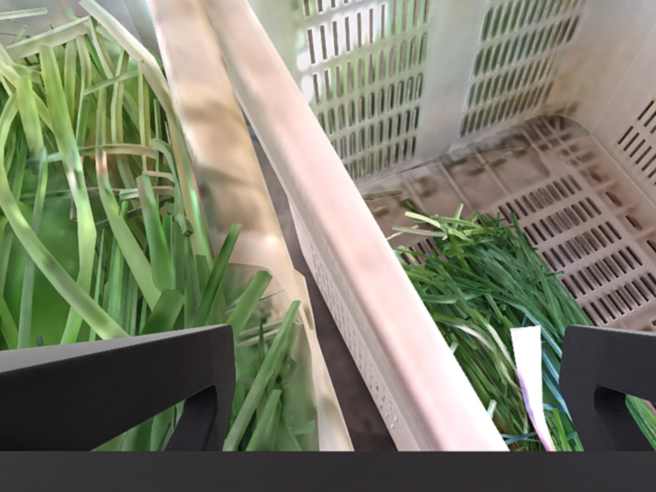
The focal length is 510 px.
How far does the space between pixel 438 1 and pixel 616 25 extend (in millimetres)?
241

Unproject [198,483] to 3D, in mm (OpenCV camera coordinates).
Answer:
(-6, 11, 24)

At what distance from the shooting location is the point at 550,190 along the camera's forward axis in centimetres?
62.0

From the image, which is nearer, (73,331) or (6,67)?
(73,331)

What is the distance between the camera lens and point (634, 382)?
0.255 feet

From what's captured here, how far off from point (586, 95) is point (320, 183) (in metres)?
0.546

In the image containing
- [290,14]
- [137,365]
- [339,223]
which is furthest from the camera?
[290,14]

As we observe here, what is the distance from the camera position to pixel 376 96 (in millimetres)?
510

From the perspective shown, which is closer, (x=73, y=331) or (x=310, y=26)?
(x=73, y=331)

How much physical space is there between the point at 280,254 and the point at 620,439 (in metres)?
0.135

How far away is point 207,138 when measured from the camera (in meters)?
0.223

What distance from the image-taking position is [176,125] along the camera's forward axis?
0.228 meters

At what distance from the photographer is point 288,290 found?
190 millimetres

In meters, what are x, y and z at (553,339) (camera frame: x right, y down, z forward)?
(0.216, 0.090, 0.480)

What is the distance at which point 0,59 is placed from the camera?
29.6 centimetres

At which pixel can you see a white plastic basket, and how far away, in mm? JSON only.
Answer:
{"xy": [426, 399], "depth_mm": 178}

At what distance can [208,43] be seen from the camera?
24.9cm

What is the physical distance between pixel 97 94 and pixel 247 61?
0.309 feet
